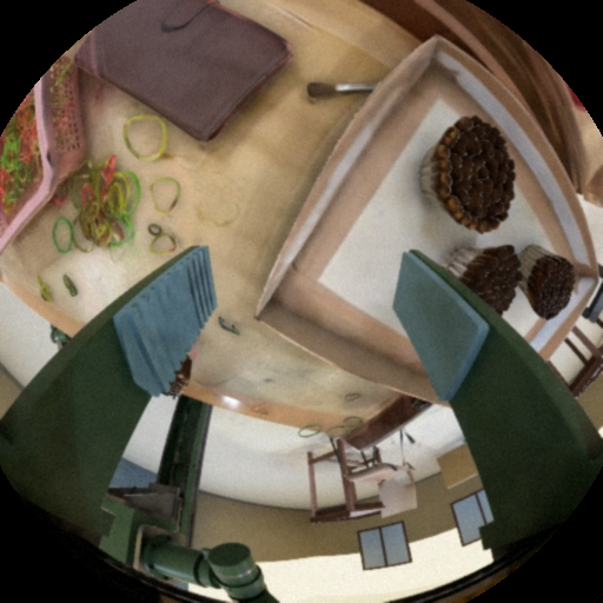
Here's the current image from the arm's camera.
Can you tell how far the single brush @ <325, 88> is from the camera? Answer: 11.2 centimeters.
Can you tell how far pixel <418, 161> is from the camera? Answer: 13.8 centimeters.
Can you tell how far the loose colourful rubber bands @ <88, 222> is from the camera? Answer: 14.4 centimeters.
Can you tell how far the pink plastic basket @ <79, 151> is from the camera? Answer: 10.2 centimeters.
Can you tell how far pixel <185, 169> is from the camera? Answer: 14.0 centimeters.
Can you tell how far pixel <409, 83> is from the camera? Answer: 10.1 centimeters.
